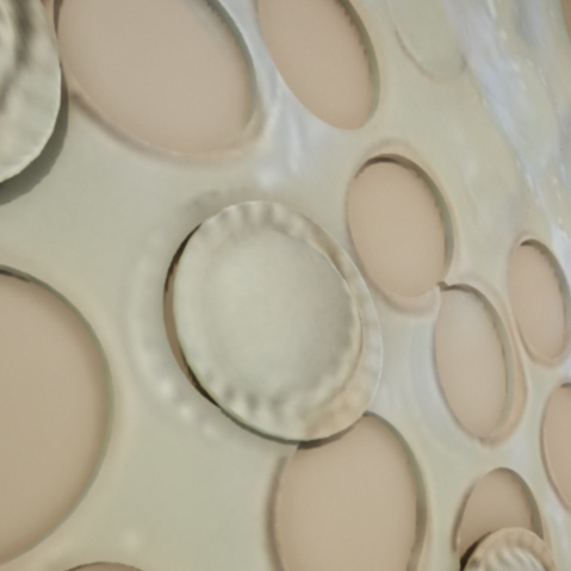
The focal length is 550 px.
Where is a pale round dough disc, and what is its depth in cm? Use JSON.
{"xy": [290, 359], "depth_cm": 10.2}
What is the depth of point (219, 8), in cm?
12.1
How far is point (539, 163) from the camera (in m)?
0.21
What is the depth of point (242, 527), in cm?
10.0
